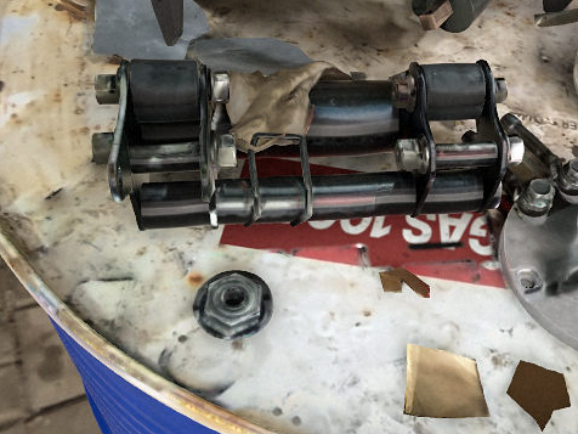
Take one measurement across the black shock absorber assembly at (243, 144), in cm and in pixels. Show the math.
Actual size: about 19.3 cm
Opposite edges: (91, 144), (523, 144)
Size in pixels = 523 - 91 = 432 px
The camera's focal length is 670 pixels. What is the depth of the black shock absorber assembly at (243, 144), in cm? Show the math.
Distance from the camera = focal length * actual size / size in pixels = 670 * 19.3 / 432 = 29.9 cm
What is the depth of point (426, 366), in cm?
30.2
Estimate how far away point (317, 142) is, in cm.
35.0
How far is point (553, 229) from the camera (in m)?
0.352
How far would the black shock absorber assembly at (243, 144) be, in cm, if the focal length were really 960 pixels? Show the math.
Distance from the camera = focal length * actual size / size in pixels = 960 * 19.3 / 432 = 42.9 cm
